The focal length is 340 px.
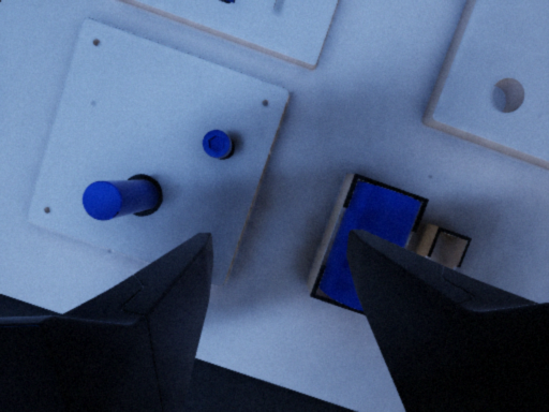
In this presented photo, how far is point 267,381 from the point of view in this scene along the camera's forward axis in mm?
195

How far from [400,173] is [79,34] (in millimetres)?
181

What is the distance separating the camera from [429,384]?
6.9 centimetres

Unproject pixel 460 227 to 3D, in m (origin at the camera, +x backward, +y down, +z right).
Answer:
(-0.187, 0.012, 0.104)

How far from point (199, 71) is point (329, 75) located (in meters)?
0.068

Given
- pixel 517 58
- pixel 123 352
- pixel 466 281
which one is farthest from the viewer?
pixel 517 58

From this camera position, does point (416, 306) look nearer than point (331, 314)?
Yes

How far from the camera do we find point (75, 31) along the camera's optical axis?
17.7 centimetres

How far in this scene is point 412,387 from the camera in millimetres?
75

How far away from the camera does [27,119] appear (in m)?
0.181

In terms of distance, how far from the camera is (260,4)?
16.8 cm

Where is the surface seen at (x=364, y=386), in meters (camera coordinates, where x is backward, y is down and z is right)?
(-0.195, 0.105, 0.052)

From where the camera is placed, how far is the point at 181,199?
176mm

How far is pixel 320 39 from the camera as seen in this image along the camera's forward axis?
0.170 metres

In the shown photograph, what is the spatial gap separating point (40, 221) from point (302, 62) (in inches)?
6.33

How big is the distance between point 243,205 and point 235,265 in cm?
3.6

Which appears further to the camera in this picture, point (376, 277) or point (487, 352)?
point (376, 277)
